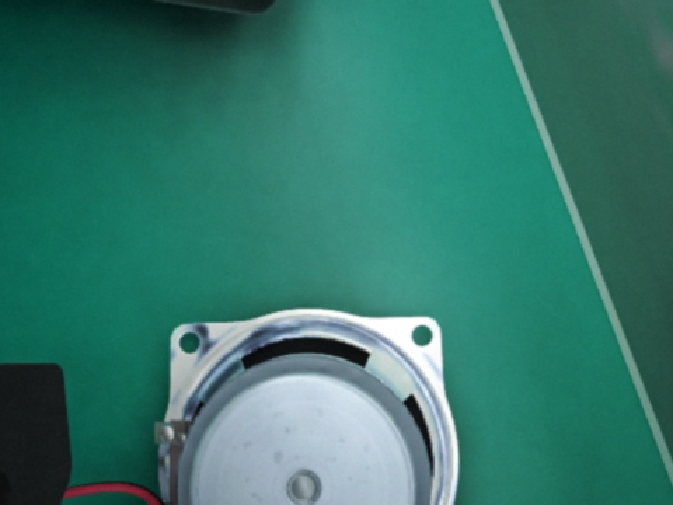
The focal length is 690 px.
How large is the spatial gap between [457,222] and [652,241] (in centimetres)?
4.7

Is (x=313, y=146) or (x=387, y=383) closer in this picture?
(x=387, y=383)

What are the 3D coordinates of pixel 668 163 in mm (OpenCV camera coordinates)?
(81, -22, 168)

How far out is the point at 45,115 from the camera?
0.550 ft

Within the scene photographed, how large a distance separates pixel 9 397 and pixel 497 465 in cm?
11.8

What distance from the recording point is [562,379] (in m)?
0.16

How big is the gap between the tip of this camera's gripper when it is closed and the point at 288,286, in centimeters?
8.4

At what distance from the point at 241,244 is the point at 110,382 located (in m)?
0.04

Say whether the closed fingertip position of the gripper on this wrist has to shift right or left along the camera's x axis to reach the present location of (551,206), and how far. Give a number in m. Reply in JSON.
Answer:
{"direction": "right", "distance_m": 0.045}

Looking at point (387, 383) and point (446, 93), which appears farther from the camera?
point (446, 93)

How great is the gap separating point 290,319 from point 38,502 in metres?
0.09

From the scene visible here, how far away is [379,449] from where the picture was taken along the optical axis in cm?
12.4

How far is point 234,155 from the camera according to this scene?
0.546ft

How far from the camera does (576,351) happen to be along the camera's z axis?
161 mm

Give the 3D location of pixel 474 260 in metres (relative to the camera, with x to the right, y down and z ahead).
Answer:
(0.033, 0.002, 0.163)

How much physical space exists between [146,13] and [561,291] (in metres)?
0.12

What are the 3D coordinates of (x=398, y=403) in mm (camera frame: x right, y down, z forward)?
(12, 28, 128)

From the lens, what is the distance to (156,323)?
16.1 cm

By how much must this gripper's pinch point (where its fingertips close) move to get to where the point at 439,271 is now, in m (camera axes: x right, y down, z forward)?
(0.018, -0.015, 0.082)

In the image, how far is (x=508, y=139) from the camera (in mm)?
168

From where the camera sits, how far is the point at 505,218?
16.5cm

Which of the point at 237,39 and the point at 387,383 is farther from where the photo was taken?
the point at 237,39

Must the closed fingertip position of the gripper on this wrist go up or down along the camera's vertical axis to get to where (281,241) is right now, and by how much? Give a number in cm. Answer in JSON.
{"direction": "up", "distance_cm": 2.2}

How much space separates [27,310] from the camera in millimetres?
161

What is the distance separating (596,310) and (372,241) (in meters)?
0.06
